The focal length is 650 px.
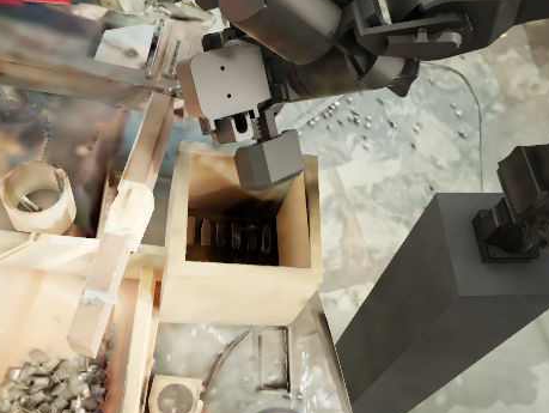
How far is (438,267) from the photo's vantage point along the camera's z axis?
0.82 m

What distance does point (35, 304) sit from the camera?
677mm

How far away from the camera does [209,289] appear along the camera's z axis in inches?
24.17

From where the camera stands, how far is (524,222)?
67.7 centimetres

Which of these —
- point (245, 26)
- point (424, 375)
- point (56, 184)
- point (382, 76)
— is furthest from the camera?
point (424, 375)

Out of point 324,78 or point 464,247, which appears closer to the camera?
point 324,78

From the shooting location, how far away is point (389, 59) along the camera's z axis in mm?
445

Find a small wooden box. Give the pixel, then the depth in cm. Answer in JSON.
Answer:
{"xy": [194, 297], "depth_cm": 63.3}

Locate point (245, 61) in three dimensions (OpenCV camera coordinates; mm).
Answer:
(-21, -105, 471)

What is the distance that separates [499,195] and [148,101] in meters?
0.47

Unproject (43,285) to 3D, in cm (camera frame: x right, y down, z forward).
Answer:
(-24.3, 8.3, 68.8)

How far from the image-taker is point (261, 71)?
478 mm

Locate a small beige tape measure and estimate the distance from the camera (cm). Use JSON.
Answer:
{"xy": [178, 410], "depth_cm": 63.0}

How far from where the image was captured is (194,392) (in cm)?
64.1

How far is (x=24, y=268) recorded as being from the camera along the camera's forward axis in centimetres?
69.4

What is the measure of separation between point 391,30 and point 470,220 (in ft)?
1.54

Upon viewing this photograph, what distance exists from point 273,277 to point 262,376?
135mm

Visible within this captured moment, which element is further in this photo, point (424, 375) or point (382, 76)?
point (424, 375)

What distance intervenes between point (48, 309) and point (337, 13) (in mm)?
445
